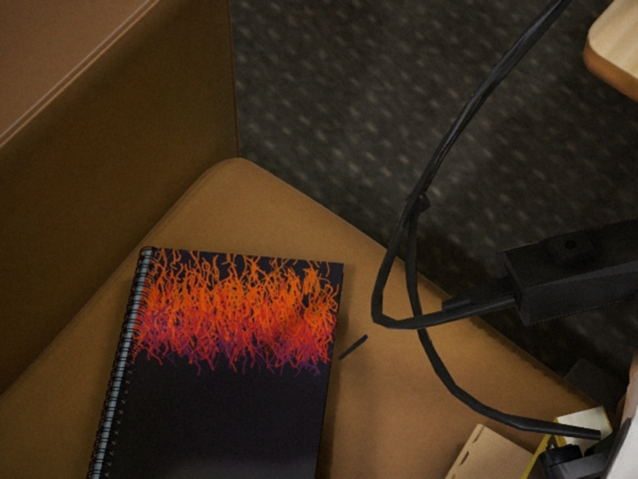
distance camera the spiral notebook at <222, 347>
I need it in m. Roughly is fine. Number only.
1.2

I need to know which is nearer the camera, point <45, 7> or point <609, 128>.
point <45, 7>

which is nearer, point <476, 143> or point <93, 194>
point <93, 194>

